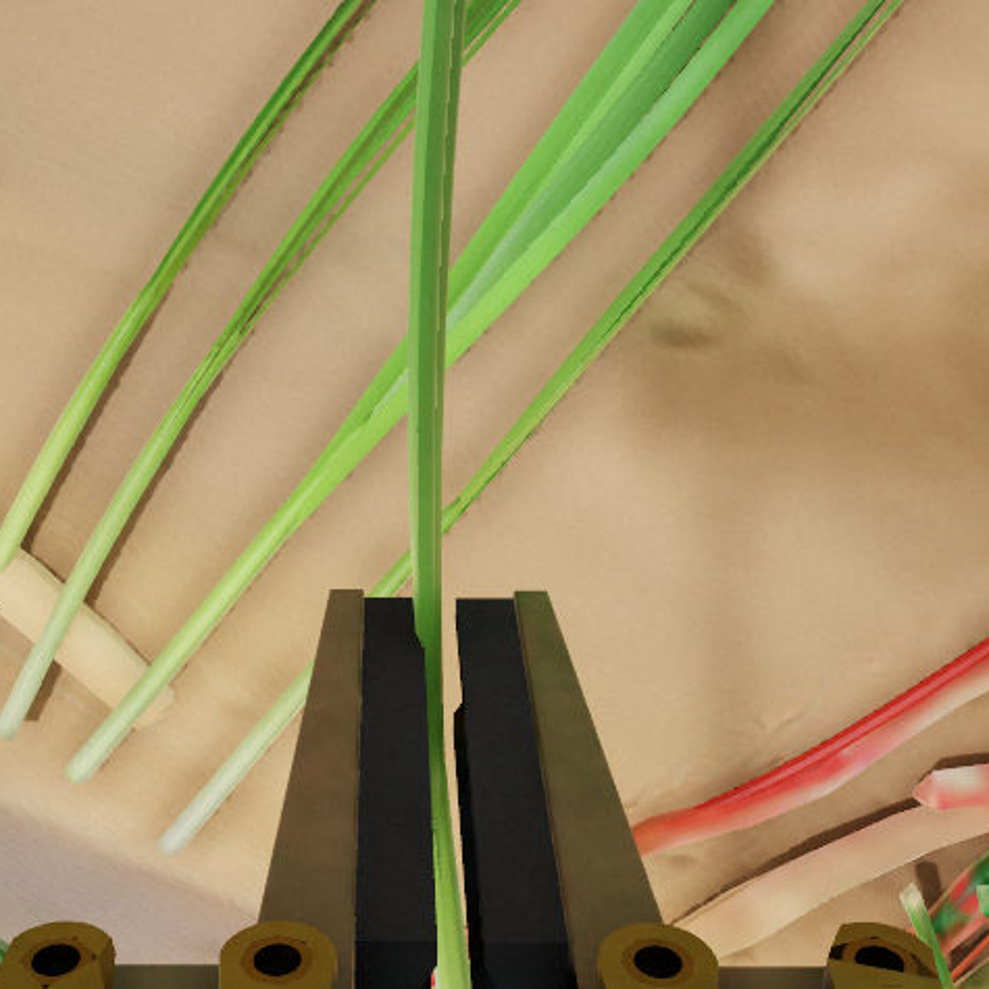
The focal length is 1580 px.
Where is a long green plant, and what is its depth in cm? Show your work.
Location: (609, 148)
Opposite edges: (597, 60), (677, 120)
Span in pixels = sqrt((677 - 597)**2 + (120 - 60)**2) = 100 px
Actual span ~ 1.8 cm
Depth = focal length * actual span / span in pixels = 1580 * 1.8 / 100 = 28.4 cm
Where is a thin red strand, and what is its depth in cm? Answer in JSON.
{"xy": [788, 771], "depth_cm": 33.7}
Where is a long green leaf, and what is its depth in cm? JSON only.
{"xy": [423, 261], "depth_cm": 17.2}
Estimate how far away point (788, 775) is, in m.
0.337
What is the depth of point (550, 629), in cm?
19.4
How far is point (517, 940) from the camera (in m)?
0.142
